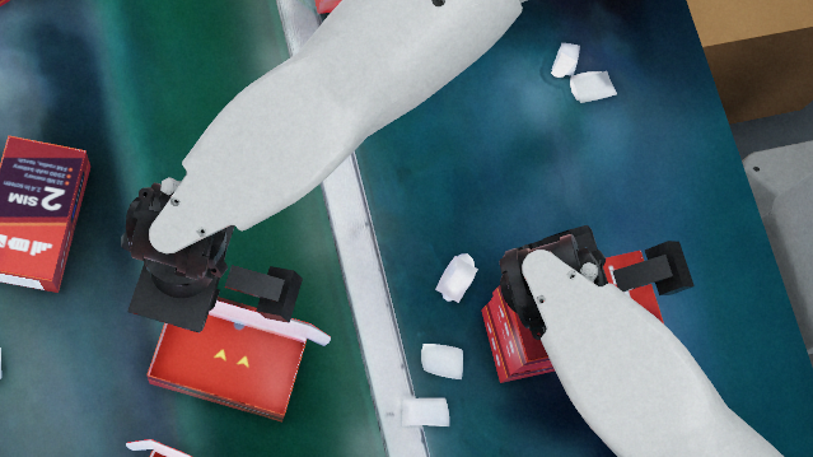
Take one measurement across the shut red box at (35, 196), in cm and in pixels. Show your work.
Physical size: about 14.7 cm
Opposite edges: (13, 283), (49, 143)
Size in the image = sqrt((49 - 13)^2 + (283 - 143)^2) = 145 px
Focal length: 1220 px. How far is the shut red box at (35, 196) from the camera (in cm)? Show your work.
Depth = focal length * physical size / size in the image = 1220 * 14.7 / 145 = 123.7 cm
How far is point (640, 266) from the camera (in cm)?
106.2
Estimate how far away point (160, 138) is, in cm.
133.0
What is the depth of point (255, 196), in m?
0.91
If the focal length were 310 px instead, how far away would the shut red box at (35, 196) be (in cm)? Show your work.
Depth = focal length * physical size / size in the image = 310 * 14.7 / 145 = 31.4 cm
